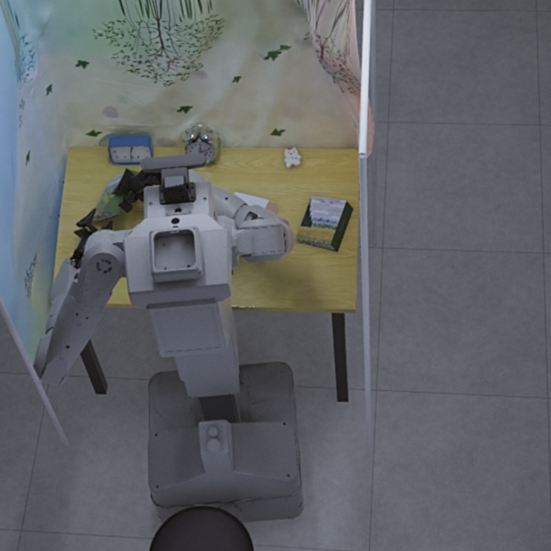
**Tell me the width of the hay time book located at 326,234 in the real world. I need it in feet. Just the number.**
0.5

